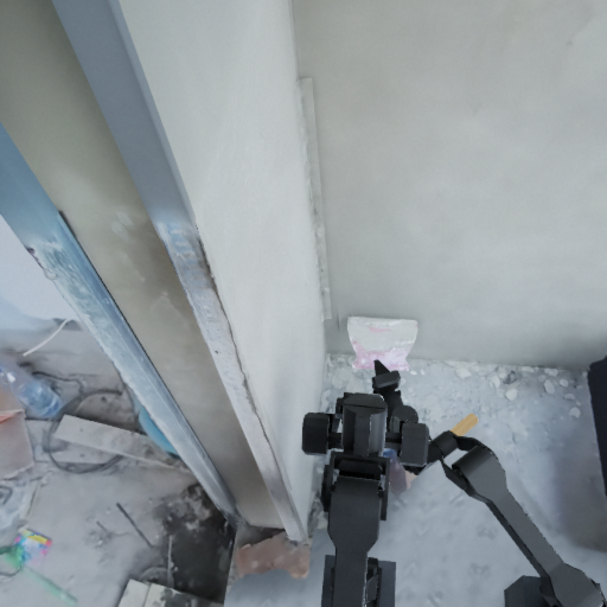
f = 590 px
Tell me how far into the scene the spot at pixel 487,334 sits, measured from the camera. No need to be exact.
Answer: Around 58 inches
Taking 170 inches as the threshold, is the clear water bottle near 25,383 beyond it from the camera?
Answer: No
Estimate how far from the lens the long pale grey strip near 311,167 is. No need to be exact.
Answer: Around 42 inches
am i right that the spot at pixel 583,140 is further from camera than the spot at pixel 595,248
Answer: No
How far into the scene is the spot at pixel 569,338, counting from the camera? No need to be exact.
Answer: Around 57 inches
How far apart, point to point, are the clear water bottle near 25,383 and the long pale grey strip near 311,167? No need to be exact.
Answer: Around 50 inches
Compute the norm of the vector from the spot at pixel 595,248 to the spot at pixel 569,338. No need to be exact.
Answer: Around 14 inches
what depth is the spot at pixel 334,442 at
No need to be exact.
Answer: Around 35 inches
